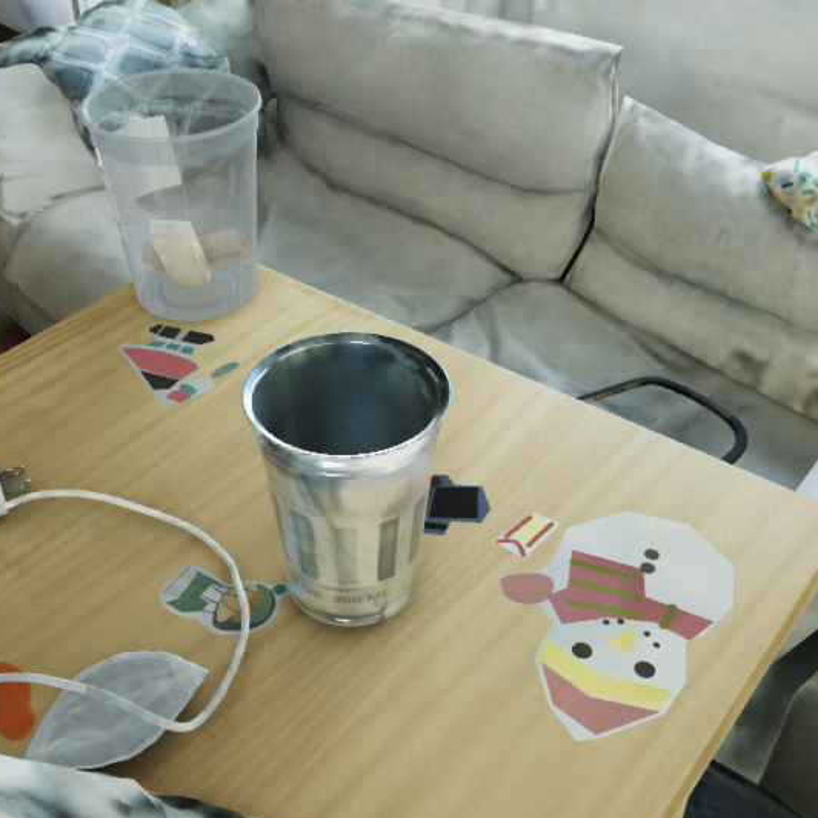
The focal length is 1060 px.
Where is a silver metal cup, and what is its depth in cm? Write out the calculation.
Position in the image: (357, 399)
Opposite edges: (305, 611), (358, 332)
Apparent size = sqrt((358 - 305)**2 + (611 - 332)**2) = 284 px
Physical size ~ 13.9 cm
Depth = focal length * physical size / apparent size = 1060 * 13.9 / 284 = 51.9 cm
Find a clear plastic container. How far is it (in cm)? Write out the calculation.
Position in the image: (179, 203)
Opposite edges: (170, 69), (170, 319)
Apparent size = 319 - 69 = 250 px
Physical size ~ 16.8 cm
Depth = focal length * physical size / apparent size = 1060 * 16.8 / 250 = 71.2 cm
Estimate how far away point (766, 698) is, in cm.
120.8
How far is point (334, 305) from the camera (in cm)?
74.4
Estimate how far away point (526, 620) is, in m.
0.524
